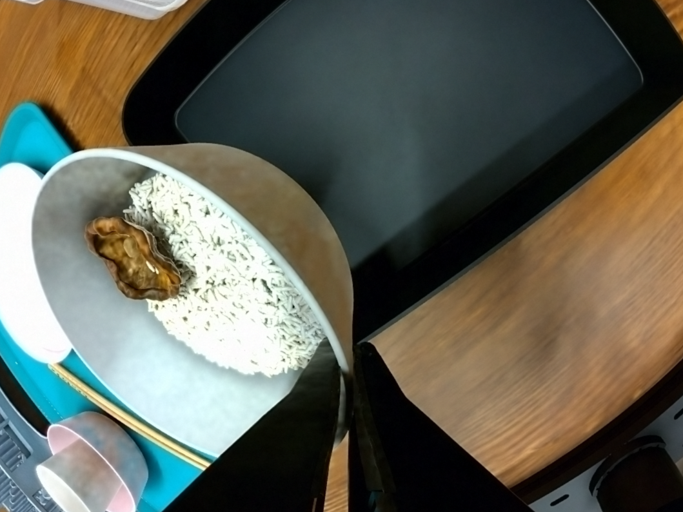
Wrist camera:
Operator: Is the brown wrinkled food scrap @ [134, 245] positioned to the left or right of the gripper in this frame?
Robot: left
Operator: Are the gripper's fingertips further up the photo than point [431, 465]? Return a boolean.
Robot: true
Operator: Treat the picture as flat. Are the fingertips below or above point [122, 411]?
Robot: above
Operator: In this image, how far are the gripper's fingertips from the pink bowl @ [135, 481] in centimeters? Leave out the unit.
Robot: 29.6
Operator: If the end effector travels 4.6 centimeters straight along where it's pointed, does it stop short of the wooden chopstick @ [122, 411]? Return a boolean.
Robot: true
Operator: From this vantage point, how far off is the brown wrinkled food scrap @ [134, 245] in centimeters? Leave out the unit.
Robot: 11.0
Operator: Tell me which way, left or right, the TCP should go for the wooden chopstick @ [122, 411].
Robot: left
